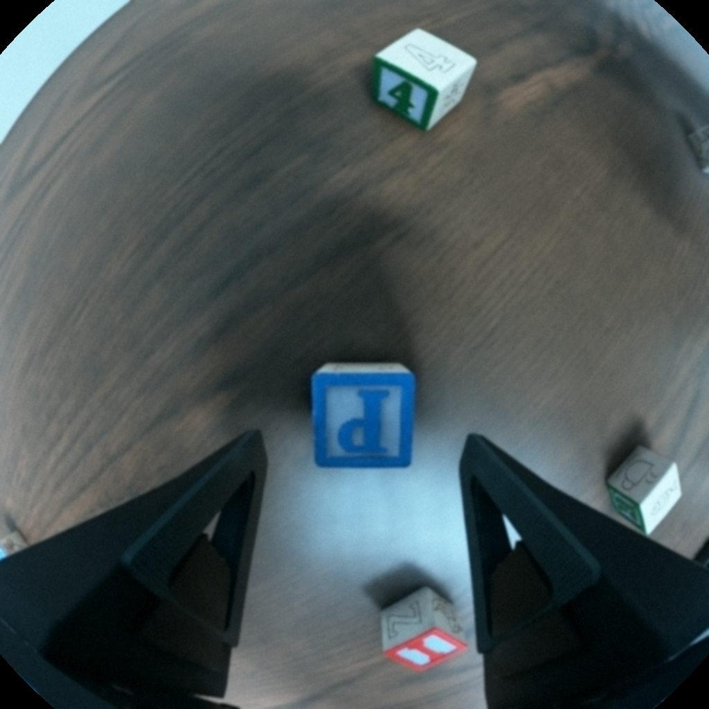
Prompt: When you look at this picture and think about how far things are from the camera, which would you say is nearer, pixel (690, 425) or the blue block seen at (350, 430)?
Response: blue block seen at (350, 430)

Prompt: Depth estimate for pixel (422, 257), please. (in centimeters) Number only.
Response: 12.0

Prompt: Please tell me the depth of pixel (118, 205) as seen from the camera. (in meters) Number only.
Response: 0.121

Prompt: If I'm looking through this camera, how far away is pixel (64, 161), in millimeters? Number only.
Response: 119

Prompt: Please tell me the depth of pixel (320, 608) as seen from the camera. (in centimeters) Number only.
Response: 13.3

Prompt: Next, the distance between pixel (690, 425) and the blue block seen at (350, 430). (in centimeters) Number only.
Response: 22.3

